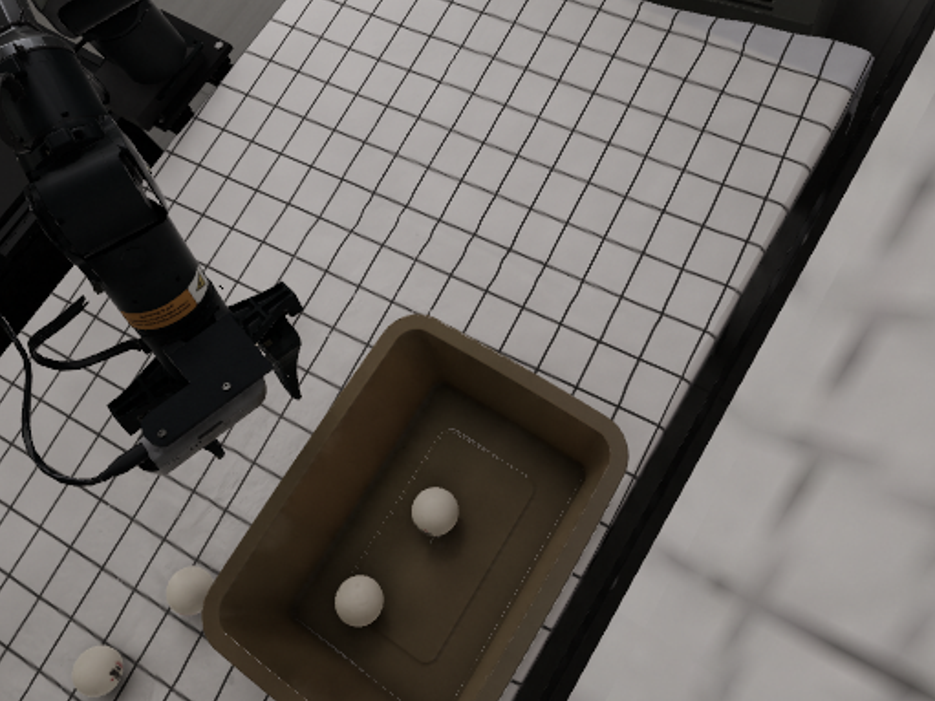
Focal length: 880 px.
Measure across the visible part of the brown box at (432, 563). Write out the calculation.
True span ≈ 23.1 cm
Edges: (285, 476), (541, 629)
Span in the image = √((541 - 285)² + (629 - 476)²) = 298 px
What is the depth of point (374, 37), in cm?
97.4
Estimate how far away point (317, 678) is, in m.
0.677
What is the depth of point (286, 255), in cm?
88.6
